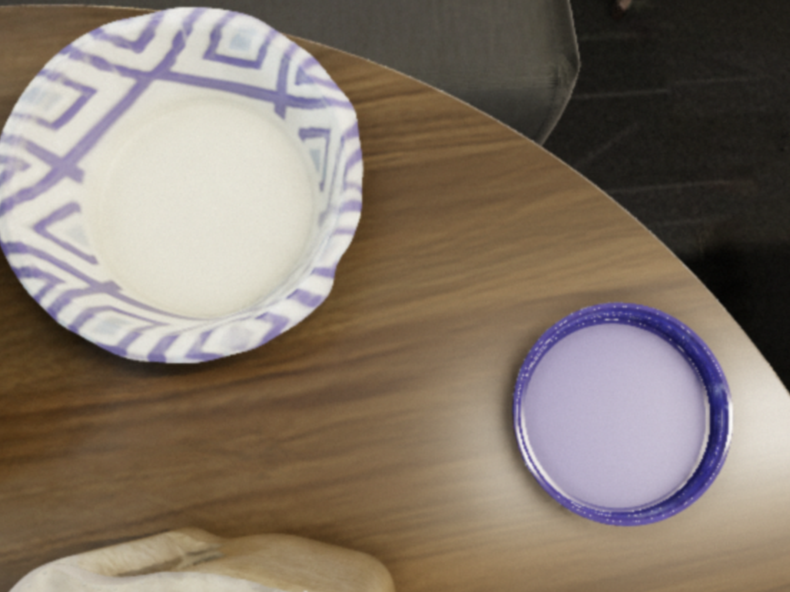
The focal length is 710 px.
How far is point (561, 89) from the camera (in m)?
1.097
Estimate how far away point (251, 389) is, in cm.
31.2
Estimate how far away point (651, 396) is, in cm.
31.9
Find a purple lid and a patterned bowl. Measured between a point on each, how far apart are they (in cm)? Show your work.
Purple lid: at (663, 396), depth ≈ 31.9 cm
Patterned bowl: at (166, 186), depth ≈ 32.3 cm
Gap across the image ≈ 24.4 cm
Depth gap = 32.3 - 31.9 = 0.4 cm
Total distance = √(gap across the image² + depth gap²) = √(24.4² + 0.4²) = 24.4 cm
